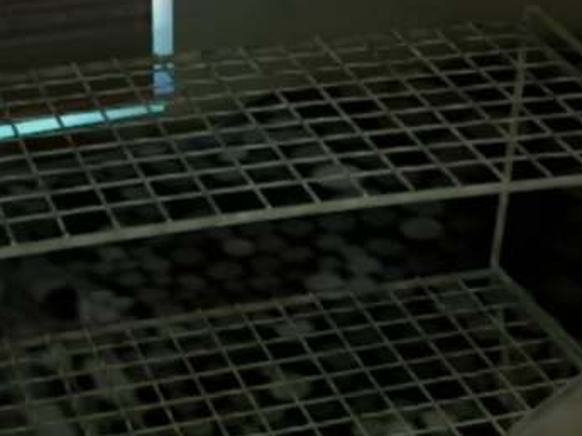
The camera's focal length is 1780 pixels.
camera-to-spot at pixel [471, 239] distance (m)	1.63
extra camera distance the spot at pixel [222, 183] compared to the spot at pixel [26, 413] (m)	0.38
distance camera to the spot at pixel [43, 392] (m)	1.40
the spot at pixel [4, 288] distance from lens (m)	1.55
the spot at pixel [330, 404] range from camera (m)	1.41
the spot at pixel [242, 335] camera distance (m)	1.49
